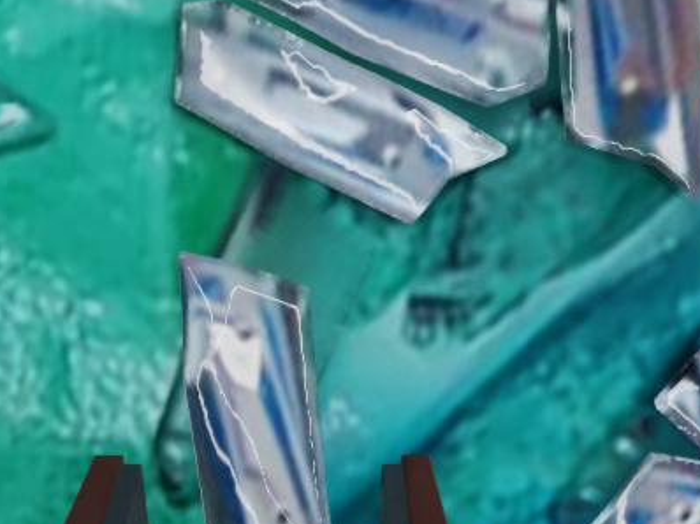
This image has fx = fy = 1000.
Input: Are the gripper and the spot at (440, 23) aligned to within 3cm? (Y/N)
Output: N.
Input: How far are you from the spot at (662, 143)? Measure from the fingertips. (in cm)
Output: 9.5
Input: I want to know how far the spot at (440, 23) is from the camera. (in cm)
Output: 17.7
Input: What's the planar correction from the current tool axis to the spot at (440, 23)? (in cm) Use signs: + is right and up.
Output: 3.0, 6.2
